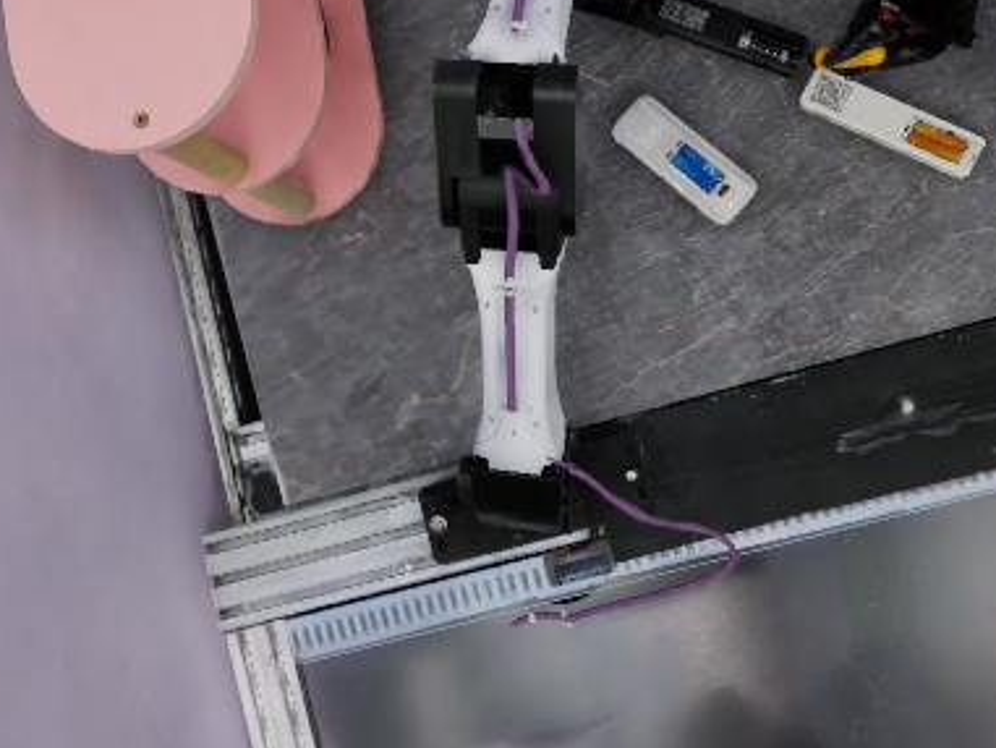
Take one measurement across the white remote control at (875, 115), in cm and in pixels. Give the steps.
Actual span ≈ 14.8 cm
Opposite edges: (808, 85), (974, 160)
Span in pixels = √((974 - 808)² + (160 - 85)²) = 182 px
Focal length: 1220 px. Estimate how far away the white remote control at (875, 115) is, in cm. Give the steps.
Distance = focal length · actual span / span in pixels = 1220 · 14.8 / 182 = 99.2 cm
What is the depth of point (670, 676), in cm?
103.0
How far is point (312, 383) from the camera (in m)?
1.14
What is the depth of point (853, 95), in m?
1.04
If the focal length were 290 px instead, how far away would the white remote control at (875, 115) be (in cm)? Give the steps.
Distance = focal length · actual span / span in pixels = 290 · 14.8 / 182 = 23.6 cm
